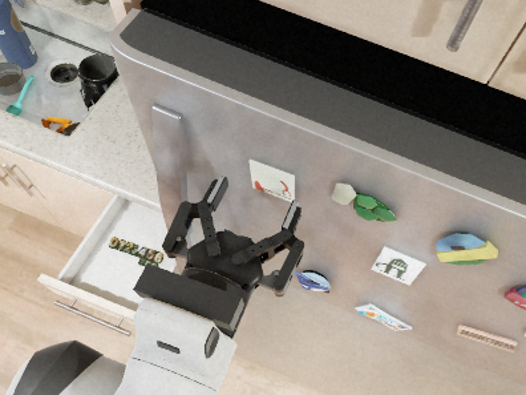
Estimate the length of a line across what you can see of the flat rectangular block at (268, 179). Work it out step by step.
Physical span ~ 5.5 cm
Edge pixels: (251, 173), (294, 189)
Span in the image = sqrt((294 - 251)**2 + (189 - 173)**2) = 46 px
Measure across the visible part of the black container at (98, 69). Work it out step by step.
Physical span ~ 13.7 cm
Edge pixels: (80, 92), (109, 57)
Span in the image = sqrt((109 - 80)**2 + (92 - 57)**2) = 45 px
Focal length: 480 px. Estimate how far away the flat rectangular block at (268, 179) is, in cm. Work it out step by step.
Distance = focal length * physical span / span in the image = 480 * 5.5 / 46 = 57.4 cm
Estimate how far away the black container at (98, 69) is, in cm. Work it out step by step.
Distance = focal length * physical span / span in the image = 480 * 13.7 / 45 = 146.1 cm
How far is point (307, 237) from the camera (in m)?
0.666
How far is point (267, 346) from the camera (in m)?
1.464
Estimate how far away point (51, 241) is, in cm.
203.1
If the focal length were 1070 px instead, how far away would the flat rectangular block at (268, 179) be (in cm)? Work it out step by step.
Distance = focal length * physical span / span in the image = 1070 * 5.5 / 46 = 127.9 cm
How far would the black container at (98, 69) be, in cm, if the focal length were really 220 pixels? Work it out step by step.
Distance = focal length * physical span / span in the image = 220 * 13.7 / 45 = 67.0 cm
